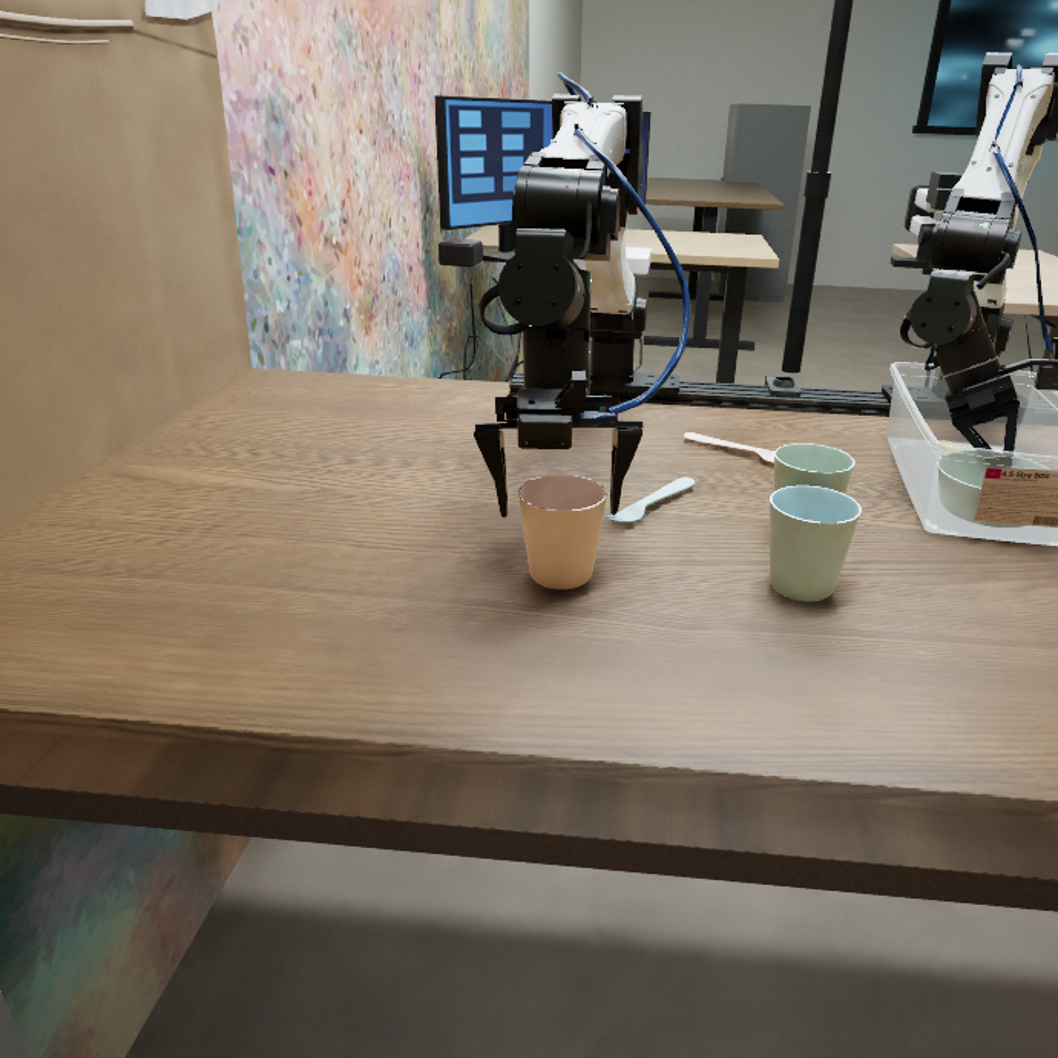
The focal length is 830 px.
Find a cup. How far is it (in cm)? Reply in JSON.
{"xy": [818, 525], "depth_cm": 67.9}
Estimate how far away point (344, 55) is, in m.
1.61
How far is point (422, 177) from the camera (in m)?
2.19
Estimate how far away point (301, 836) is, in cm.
50.6
